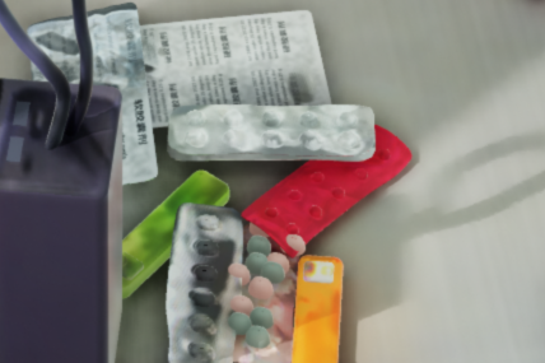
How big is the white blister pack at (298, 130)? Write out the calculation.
Actual size ≈ 8.7 cm
Edges: (168, 130), (374, 130)
Apparent size = 374 - 168 = 206 px
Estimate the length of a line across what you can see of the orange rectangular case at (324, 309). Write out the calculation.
Actual size ≈ 1.8 cm
Edges: (295, 308), (341, 311)
Apparent size = sqrt((341 - 295)^2 + (311 - 308)^2) = 46 px
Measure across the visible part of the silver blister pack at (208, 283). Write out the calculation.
Actual size ≈ 3.0 cm
Edges: (168, 282), (241, 284)
Apparent size = sqrt((241 - 168)^2 + (284 - 282)^2) = 73 px
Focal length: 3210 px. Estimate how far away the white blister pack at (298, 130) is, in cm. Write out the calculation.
Depth = focal length * actual size / apparent size = 3210 * 8.7 / 206 = 135.6 cm
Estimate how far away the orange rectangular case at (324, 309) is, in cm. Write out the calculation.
Depth = focal length * actual size / apparent size = 3210 * 1.8 / 46 = 125.6 cm
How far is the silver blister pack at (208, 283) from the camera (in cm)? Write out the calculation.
Depth = focal length * actual size / apparent size = 3210 * 3.0 / 73 = 131.9 cm
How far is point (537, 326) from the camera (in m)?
1.298
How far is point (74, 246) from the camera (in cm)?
119.3
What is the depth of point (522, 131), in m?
1.374
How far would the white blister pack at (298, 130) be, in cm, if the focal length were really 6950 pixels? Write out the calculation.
Depth = focal length * actual size / apparent size = 6950 * 8.7 / 206 = 293.5 cm
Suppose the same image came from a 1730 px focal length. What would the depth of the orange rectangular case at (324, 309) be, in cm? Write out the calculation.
Depth = focal length * actual size / apparent size = 1730 * 1.8 / 46 = 67.7 cm
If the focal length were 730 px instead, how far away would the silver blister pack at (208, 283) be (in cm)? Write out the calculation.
Depth = focal length * actual size / apparent size = 730 * 3.0 / 73 = 30.0 cm
